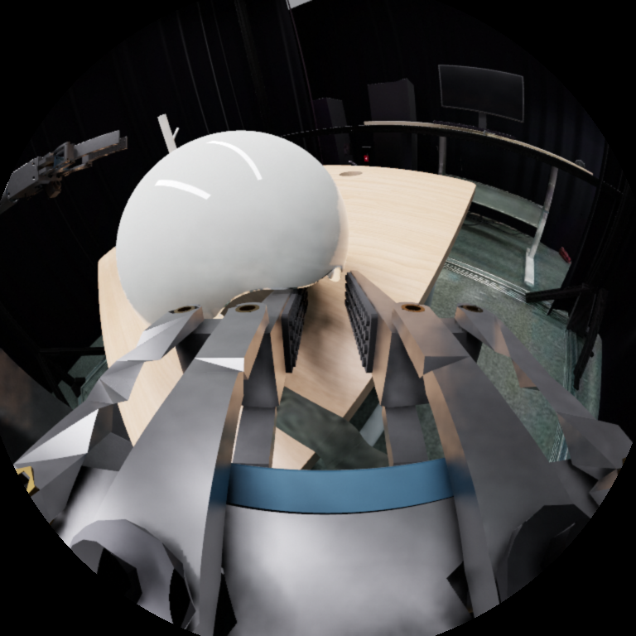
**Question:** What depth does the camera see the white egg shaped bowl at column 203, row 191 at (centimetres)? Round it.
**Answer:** About 6 cm from the camera.

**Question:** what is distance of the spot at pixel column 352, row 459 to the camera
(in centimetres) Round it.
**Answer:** 10 cm, roughly.

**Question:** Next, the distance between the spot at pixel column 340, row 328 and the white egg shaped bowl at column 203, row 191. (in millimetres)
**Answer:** Estimated: 110 mm.

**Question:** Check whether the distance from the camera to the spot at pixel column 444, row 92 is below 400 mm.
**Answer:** no

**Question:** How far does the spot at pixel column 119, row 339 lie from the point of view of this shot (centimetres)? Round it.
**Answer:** The camera is 18 cm from the spot at pixel column 119, row 339.

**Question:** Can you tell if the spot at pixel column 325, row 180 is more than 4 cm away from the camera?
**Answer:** yes

